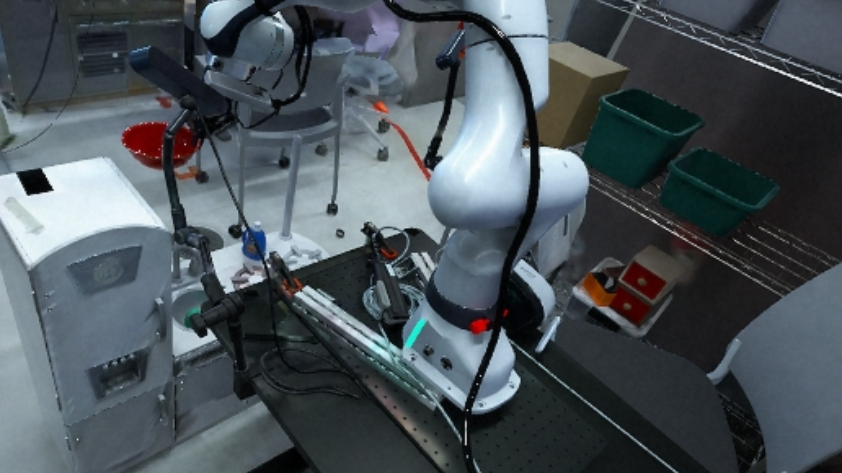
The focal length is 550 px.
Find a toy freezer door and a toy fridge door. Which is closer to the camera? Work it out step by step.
Toy freezer door: at (111, 450), depth ≈ 137.8 cm
Toy fridge door: at (84, 294), depth ≈ 101.5 cm
Comparison: 101.5 < 137.8
Closer: toy fridge door
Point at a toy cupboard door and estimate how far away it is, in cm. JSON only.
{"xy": [214, 387], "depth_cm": 151.3}
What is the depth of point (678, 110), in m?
1.805
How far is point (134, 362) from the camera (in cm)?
125.4
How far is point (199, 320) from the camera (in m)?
0.770
